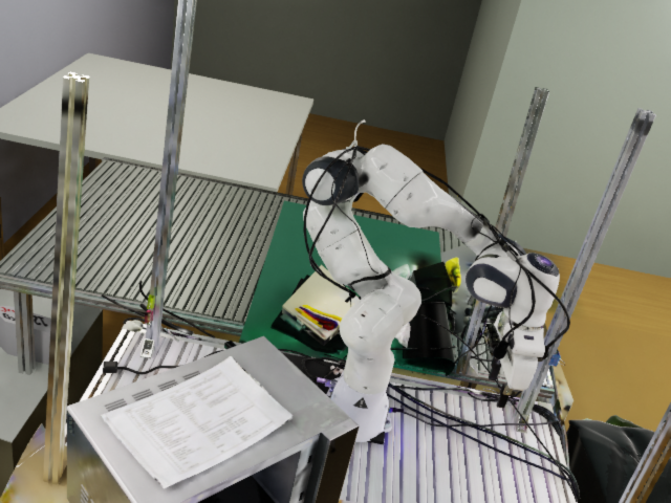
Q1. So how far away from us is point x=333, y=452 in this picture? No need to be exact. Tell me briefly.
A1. From the lens, point x=333, y=452 is about 138 cm away.

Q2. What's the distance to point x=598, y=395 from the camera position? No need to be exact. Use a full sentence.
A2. The distance between the camera and point x=598, y=395 comes out to 328 cm.

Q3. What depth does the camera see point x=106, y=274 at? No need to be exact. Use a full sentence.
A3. Relative to the camera, point x=106, y=274 sits at a depth of 222 cm.

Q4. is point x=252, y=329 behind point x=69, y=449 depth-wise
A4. yes

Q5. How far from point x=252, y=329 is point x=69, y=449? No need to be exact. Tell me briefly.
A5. Straight-line distance, point x=69, y=449 to point x=252, y=329: 82 cm.

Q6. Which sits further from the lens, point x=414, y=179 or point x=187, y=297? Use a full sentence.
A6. Given point x=187, y=297 and point x=414, y=179, the farther one from the lens is point x=187, y=297.

